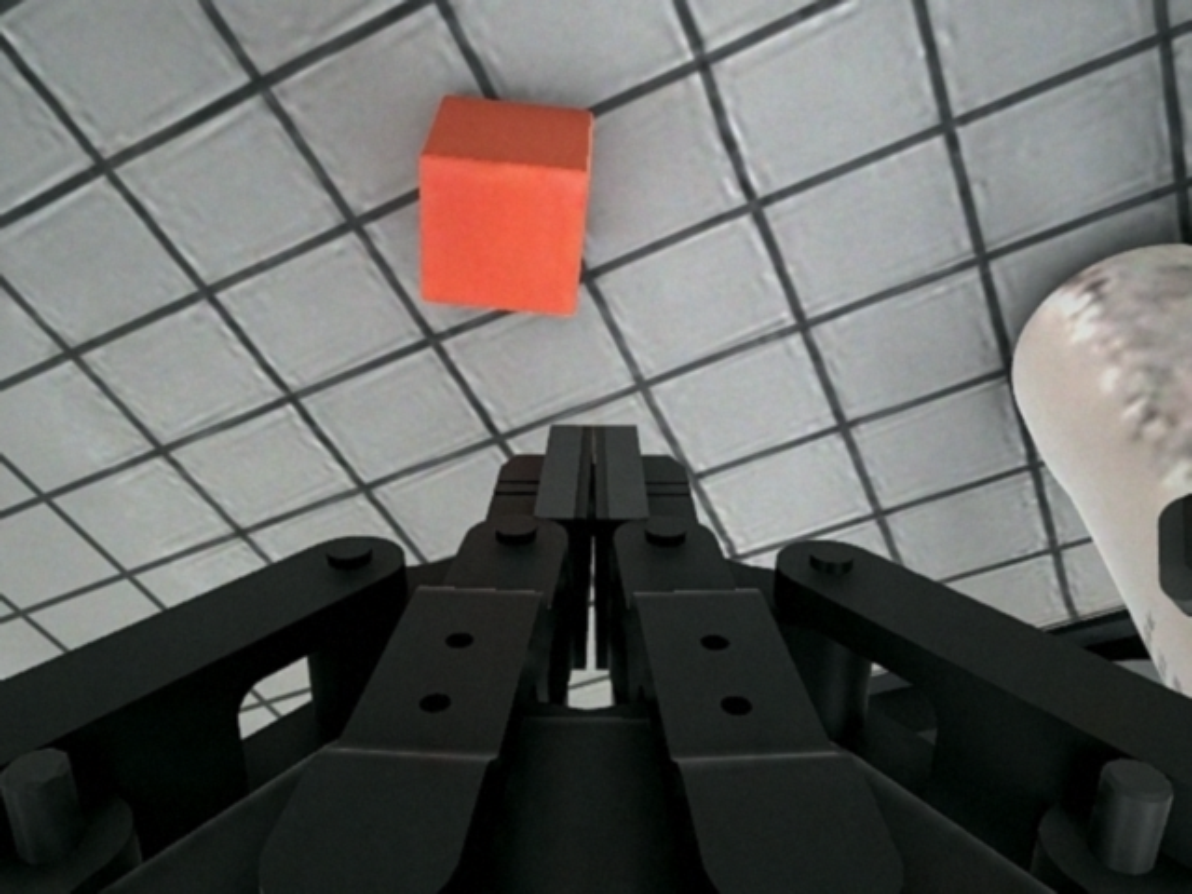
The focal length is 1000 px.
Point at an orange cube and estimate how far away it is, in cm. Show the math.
Position in the image: (483, 237)
Opposite edges: (490, 308), (511, 102)
Apparent span = √((511 - 490)² + (308 - 102)²) = 207 px
Actual span ≈ 4.7 cm
Depth = focal length · actual span / apparent span = 1000 · 4.7 / 207 = 22.7 cm
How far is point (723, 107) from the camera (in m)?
0.231
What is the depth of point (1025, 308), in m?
0.264
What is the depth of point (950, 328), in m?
0.268
